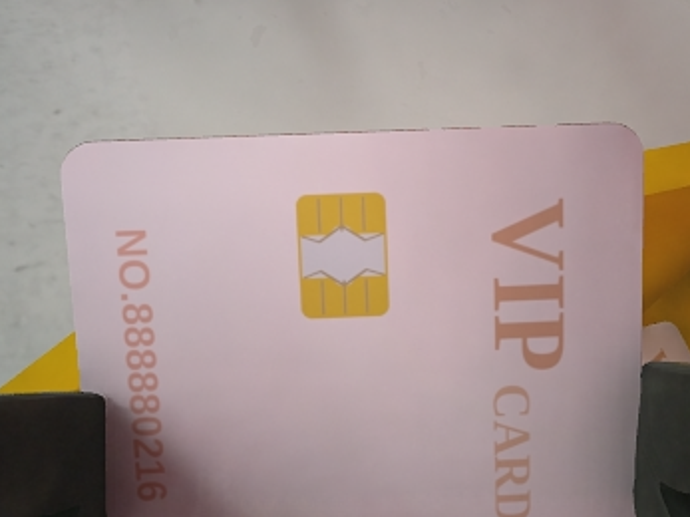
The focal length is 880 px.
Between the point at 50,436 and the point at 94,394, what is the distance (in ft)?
0.041

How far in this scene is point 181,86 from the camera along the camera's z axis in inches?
10.12

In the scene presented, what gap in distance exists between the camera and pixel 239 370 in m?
0.084

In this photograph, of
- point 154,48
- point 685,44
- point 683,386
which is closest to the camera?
point 683,386

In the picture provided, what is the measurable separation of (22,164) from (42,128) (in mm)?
13

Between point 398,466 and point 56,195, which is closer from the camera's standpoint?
point 398,466

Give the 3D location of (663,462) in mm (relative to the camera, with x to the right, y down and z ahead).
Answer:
(27, 17, 73)

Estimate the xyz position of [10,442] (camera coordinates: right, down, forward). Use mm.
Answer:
(-24, 13, 65)

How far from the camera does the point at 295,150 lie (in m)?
0.081

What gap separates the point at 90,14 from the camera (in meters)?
0.264

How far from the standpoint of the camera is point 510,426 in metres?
0.085

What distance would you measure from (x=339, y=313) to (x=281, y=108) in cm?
18.5

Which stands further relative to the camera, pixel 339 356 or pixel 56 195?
pixel 56 195

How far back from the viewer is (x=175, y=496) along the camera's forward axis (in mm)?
87

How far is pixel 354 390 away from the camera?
85 mm

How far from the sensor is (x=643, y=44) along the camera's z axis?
1.015ft

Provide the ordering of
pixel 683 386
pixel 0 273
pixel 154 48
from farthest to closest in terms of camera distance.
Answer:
pixel 154 48 > pixel 0 273 > pixel 683 386

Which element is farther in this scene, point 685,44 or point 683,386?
point 685,44

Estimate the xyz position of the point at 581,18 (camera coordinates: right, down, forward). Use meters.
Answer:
(0.085, -0.086, 0.309)

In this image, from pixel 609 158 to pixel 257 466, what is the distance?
4.5 cm

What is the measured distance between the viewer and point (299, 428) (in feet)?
0.280

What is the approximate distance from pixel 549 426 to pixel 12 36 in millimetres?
219
